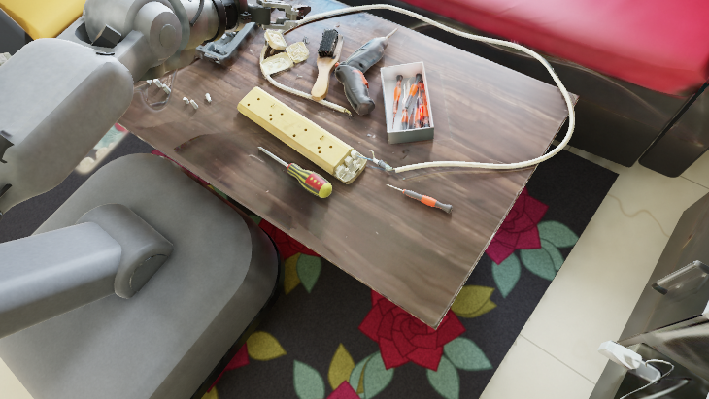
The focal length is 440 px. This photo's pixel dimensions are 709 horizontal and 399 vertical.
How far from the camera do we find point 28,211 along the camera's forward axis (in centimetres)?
147.6

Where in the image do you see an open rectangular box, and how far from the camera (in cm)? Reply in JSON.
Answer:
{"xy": [418, 134], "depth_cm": 80.4}

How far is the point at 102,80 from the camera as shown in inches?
17.57

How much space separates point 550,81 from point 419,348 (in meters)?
0.752

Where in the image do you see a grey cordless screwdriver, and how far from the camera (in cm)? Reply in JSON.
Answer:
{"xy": [363, 106], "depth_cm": 83.9}

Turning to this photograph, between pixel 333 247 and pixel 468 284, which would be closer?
pixel 333 247

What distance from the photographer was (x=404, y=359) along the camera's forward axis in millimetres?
1098

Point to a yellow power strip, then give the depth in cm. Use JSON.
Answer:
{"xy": [346, 169], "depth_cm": 80.3}

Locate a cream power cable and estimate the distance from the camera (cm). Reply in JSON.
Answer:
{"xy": [552, 70], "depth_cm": 83.7}

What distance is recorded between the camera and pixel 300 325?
3.853ft

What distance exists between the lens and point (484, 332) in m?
1.096

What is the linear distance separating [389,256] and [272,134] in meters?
0.352

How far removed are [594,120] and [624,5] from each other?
0.942 ft

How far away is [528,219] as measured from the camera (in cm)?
120.1

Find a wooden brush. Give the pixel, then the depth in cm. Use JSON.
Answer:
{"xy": [333, 52], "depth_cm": 92.8}

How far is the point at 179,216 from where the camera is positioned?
1.061m

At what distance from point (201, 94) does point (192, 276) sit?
404mm

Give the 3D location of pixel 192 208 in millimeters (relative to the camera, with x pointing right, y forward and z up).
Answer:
(-394, 1071, -21)

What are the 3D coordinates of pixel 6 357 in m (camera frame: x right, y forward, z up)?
(-0.781, 0.993, -0.355)

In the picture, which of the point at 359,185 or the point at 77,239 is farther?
the point at 77,239

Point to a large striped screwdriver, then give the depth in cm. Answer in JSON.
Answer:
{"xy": [314, 179], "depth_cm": 78.2}

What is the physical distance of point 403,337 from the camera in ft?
3.678

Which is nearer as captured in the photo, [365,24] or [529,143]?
[529,143]
